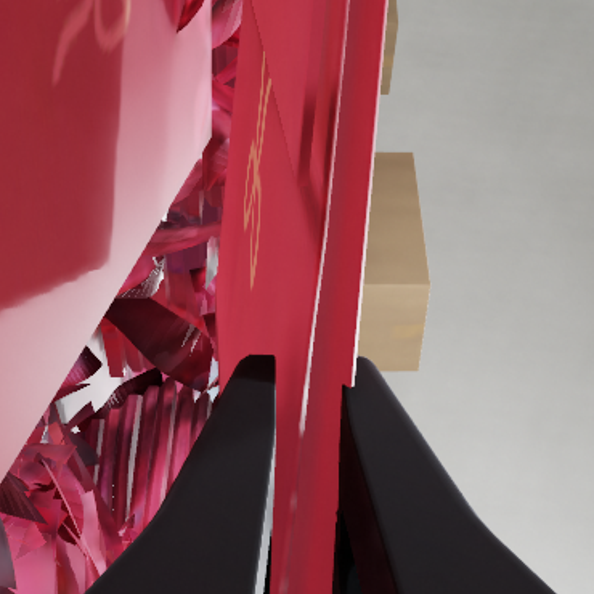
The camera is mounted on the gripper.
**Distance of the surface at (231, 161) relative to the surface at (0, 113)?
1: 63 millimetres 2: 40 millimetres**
1

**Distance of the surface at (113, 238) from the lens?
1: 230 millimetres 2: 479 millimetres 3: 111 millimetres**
1

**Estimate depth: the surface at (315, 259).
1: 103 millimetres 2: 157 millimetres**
1

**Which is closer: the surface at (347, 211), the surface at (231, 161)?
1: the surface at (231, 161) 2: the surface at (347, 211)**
2

